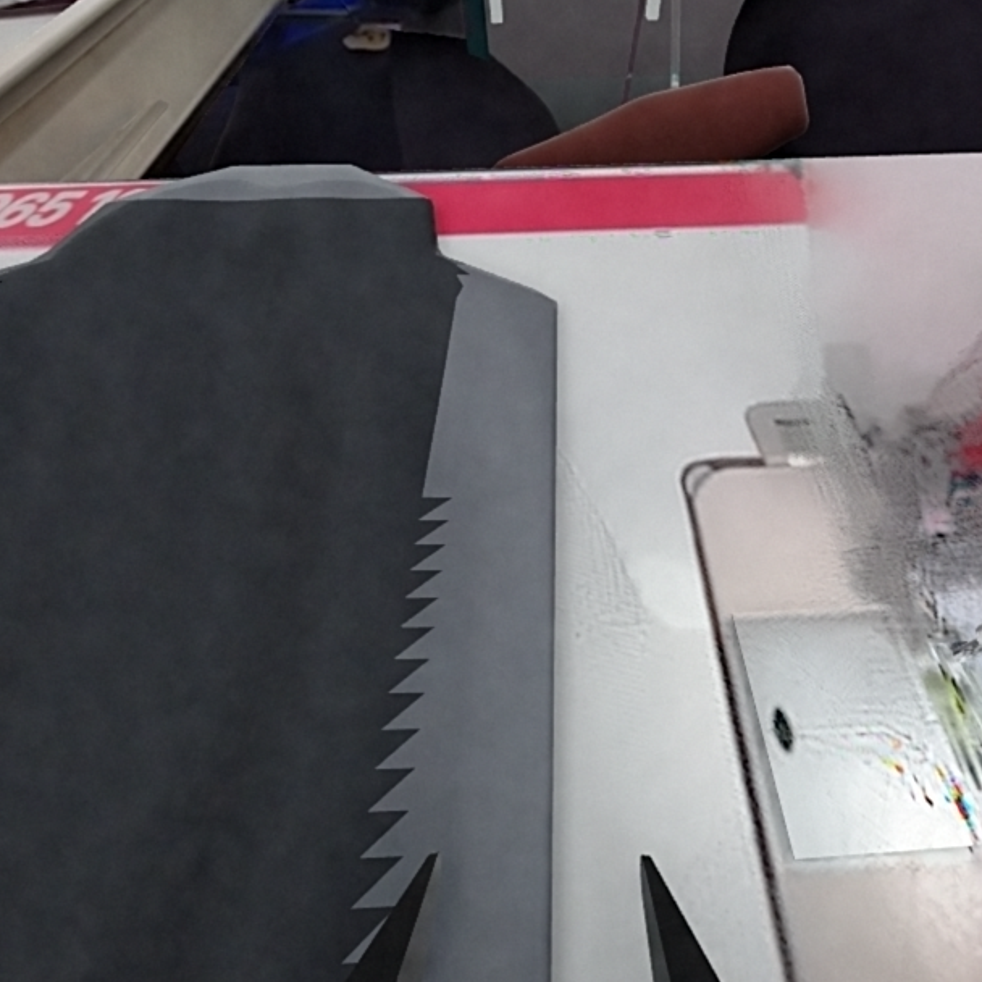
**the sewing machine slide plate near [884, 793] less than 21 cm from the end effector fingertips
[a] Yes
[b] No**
a

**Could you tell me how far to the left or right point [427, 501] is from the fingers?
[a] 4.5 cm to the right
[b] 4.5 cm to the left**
b

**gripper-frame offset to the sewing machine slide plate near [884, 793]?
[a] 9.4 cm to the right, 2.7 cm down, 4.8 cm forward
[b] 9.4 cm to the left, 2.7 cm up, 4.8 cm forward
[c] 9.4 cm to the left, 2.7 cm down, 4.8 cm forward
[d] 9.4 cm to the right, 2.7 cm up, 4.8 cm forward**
a

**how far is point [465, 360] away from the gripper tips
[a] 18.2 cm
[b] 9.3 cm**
a

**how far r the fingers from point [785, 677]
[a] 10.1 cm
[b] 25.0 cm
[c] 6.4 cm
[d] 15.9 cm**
a

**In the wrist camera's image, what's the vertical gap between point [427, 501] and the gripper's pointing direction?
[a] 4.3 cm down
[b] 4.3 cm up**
b

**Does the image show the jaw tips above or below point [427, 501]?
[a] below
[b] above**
a

